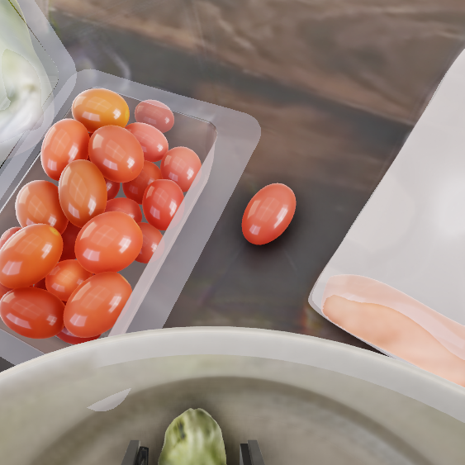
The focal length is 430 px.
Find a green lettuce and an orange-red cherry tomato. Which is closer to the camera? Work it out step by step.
Green lettuce: pixel (16, 87), depth: about 22.3 cm
Orange-red cherry tomato: pixel (101, 292), depth: about 18.0 cm
Depths: 18.0 < 22.3
Answer: orange-red cherry tomato
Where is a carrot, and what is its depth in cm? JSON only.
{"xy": [382, 319], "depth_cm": 17.1}
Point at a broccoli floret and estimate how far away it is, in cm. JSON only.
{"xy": [188, 450], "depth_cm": 16.5}
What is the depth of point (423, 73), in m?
0.244
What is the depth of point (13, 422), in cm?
12.9
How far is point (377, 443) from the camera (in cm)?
17.6
